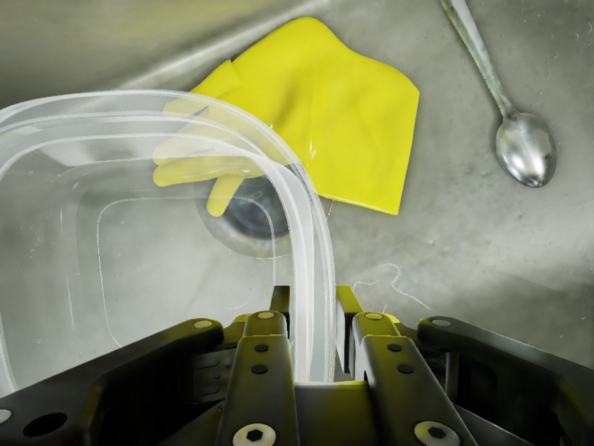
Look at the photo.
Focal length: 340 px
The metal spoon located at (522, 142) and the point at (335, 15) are 0.164 m apart.
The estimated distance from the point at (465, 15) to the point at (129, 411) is 0.295 m.
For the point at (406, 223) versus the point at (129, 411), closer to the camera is the point at (129, 411).
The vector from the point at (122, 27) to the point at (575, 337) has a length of 0.389 m.
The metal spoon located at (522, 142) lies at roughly 0.242 m from the camera.
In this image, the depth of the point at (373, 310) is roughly 0.283 m.
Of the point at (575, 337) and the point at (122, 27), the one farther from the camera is the point at (575, 337).
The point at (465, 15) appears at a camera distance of 0.241 m.
